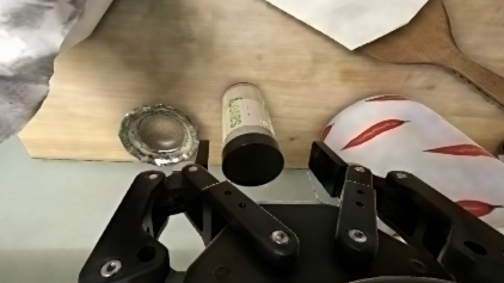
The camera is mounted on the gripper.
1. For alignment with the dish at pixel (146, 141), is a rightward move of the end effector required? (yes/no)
no
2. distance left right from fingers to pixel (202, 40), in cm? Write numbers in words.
left by four centimetres
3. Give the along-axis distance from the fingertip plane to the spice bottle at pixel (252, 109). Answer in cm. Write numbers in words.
five centimetres
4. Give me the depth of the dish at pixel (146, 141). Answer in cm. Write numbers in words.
twenty-nine centimetres
